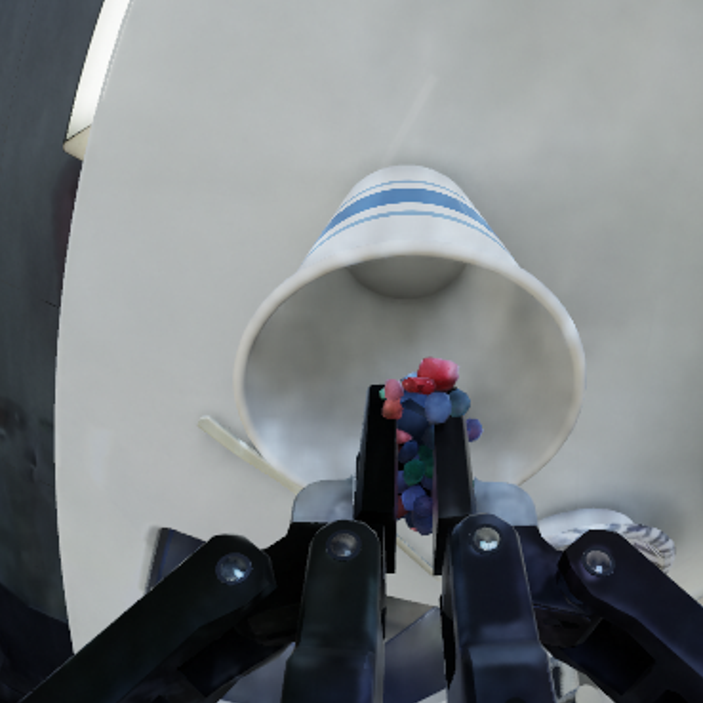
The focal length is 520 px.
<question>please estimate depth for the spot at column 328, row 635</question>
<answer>2.7 inches.</answer>
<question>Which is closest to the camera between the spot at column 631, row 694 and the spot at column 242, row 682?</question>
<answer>The spot at column 631, row 694.</answer>
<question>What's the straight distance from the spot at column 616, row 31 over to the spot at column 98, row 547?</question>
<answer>19.9 inches.</answer>
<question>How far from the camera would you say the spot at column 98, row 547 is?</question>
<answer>16.0 inches.</answer>
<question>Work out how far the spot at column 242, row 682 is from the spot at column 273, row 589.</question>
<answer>34.3 inches.</answer>
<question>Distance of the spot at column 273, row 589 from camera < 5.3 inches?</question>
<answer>Yes.</answer>
